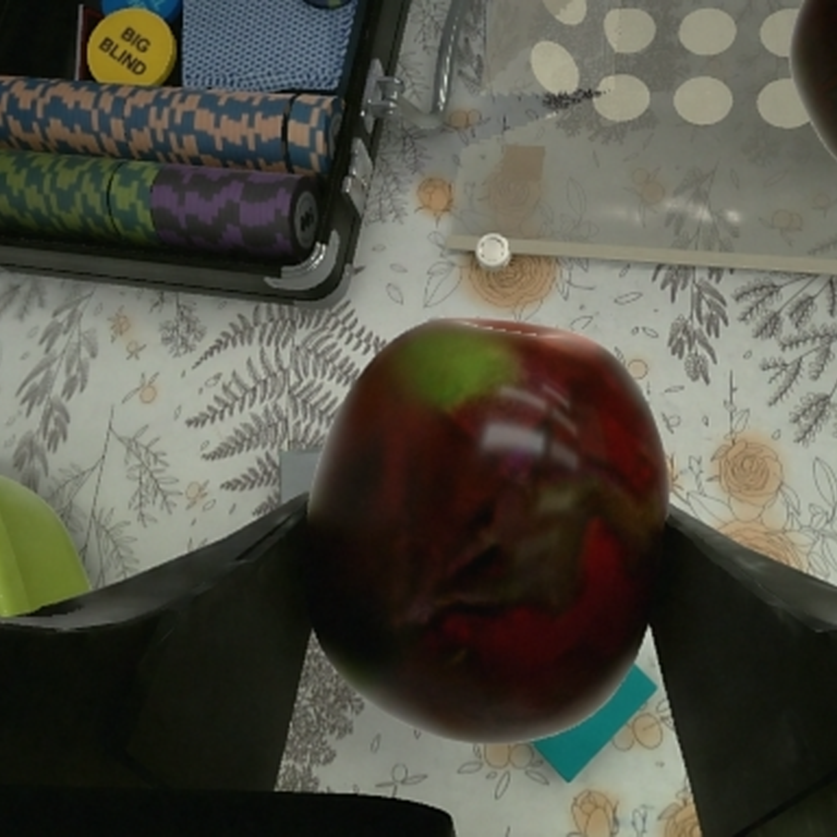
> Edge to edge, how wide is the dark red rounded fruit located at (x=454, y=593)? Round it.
7 cm.
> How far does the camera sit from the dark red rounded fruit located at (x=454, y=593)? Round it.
11 cm.
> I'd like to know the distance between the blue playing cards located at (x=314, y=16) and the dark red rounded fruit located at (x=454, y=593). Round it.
34 cm.
